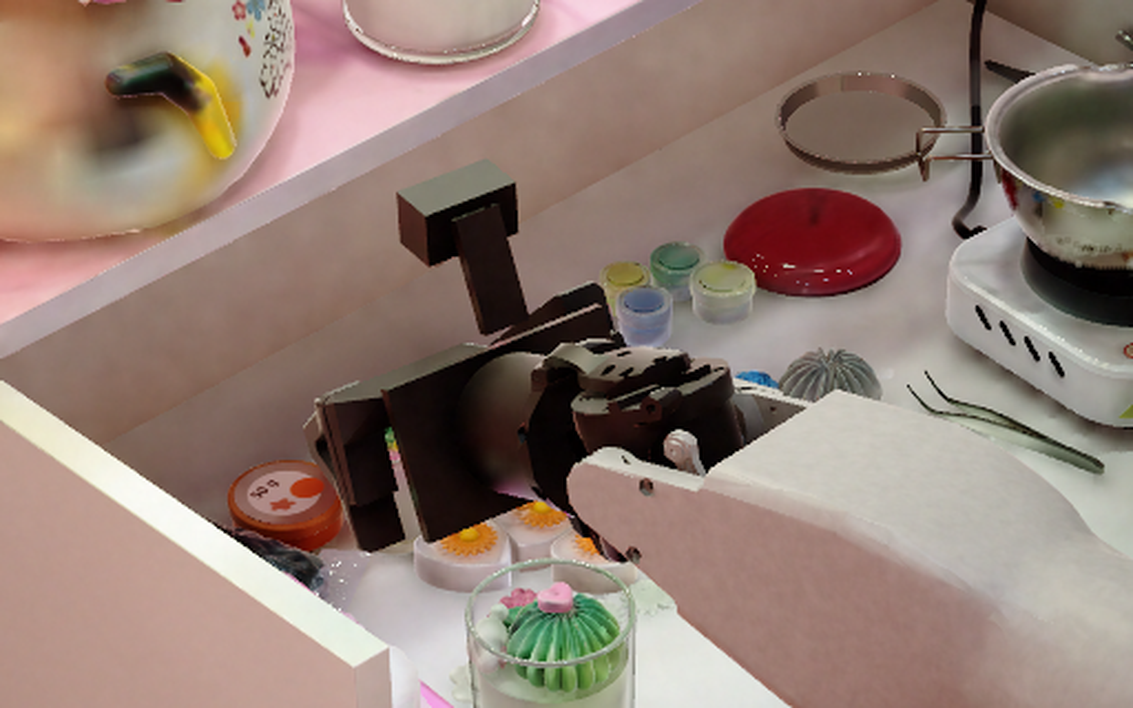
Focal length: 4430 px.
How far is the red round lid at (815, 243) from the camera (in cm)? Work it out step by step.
True size: about 9.8 cm
Edge pixels: (724, 243), (902, 243)
Size in the image = 902 - 724 = 178 px
Distance from the camera = focal length * true size / size in the image = 4430 * 9.8 / 178 = 243.9 cm
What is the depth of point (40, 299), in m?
1.932
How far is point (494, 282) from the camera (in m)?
1.747
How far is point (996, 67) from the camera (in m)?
2.574
